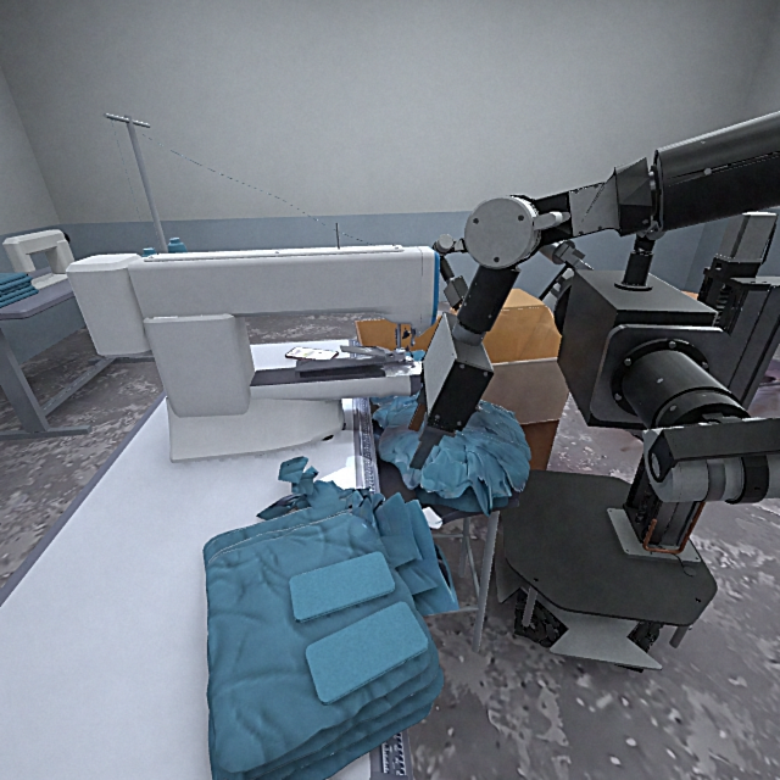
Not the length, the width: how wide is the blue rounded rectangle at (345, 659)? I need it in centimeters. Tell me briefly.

Roughly 5.9 cm.

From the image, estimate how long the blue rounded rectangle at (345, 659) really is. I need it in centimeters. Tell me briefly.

It comes to about 11.6 cm.

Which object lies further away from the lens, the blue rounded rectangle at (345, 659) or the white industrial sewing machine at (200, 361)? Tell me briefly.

The white industrial sewing machine lies farther out.

